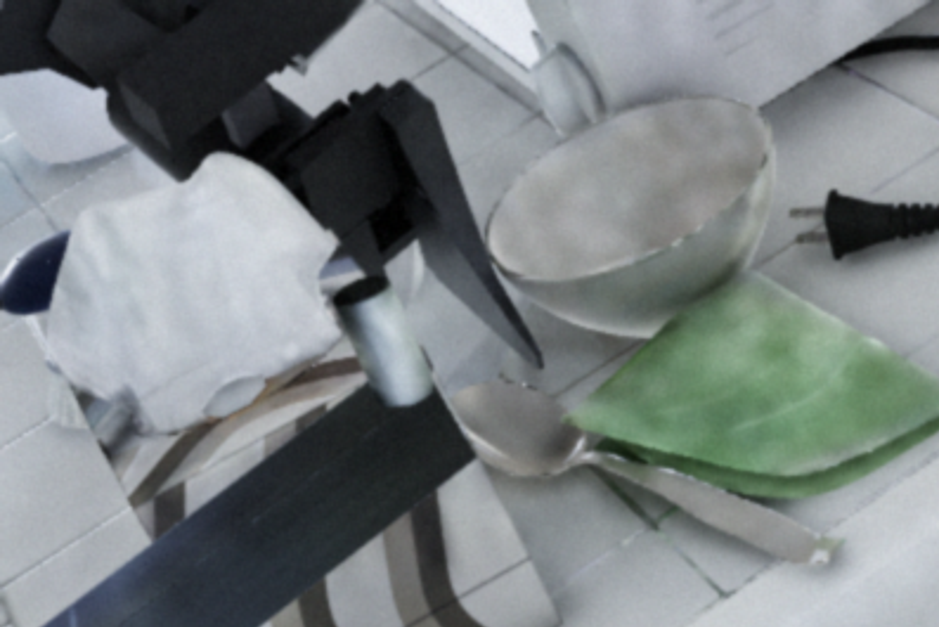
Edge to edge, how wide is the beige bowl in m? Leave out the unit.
0.125
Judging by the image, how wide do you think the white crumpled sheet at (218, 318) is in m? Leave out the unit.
0.104
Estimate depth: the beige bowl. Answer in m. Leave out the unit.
1.096
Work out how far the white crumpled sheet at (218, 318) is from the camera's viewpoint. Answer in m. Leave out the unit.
0.865
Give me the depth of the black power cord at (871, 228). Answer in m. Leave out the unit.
1.038
